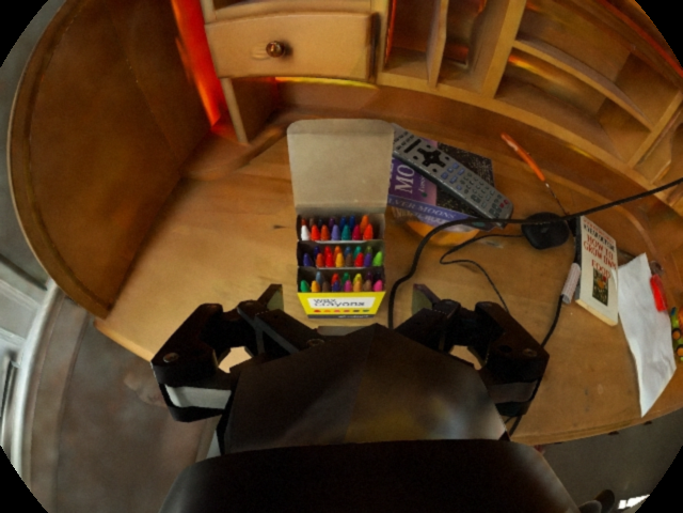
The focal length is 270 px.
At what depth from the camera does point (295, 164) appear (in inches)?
7.27

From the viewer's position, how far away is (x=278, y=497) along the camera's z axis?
0.056ft

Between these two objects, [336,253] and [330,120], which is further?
[336,253]

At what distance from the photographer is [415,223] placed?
1.011ft

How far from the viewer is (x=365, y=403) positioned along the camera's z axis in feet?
0.10

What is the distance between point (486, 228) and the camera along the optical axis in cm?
28.5

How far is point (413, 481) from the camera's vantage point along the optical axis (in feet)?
0.06

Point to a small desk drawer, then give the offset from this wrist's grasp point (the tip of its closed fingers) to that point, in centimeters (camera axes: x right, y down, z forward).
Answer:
(271, 48), offset (-8.0, -25.0, 3.9)

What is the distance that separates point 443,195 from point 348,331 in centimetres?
22.7

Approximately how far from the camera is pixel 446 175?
0.899 feet

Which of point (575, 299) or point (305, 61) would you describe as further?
point (575, 299)

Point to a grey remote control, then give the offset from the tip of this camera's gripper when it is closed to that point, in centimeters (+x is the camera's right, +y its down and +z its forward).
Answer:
(456, 183), offset (12.3, -10.5, 8.7)

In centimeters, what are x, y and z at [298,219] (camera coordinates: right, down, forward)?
(-3.6, -3.1, 22.0)

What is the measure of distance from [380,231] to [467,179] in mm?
136

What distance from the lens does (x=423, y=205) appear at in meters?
0.28

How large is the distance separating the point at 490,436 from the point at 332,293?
182 mm

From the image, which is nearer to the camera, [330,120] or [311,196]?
[330,120]

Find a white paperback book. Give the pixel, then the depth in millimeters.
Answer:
(601, 285), 283 millimeters

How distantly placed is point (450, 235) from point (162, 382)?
30.6 centimetres

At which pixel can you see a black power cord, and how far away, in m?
[390,321], 0.280 m

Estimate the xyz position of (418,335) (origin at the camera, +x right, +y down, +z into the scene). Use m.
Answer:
(0.027, 0.027, 0.088)
